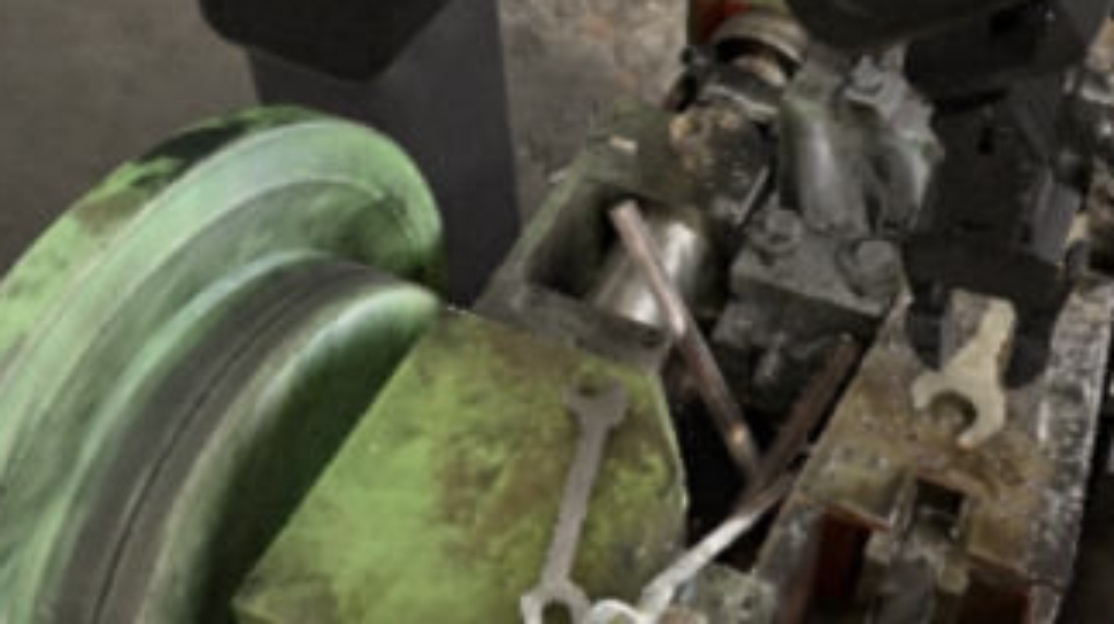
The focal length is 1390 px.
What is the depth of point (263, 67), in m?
1.03
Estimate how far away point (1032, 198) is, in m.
0.72
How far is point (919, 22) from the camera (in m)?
0.61
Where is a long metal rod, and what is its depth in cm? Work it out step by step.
Position in the image: (715, 401)
Edges: (620, 203), (754, 471)
Size in pixels = √((754 - 620)² + (471 - 203)²) = 300 px
True size ≈ 19.9 cm
Depth = focal length × true size / size in pixels = 1390 × 19.9 / 300 = 92.2 cm
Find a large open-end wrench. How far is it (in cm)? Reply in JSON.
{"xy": [967, 387], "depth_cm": 88.0}
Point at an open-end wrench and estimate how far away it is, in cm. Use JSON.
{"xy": [594, 415], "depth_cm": 82.0}
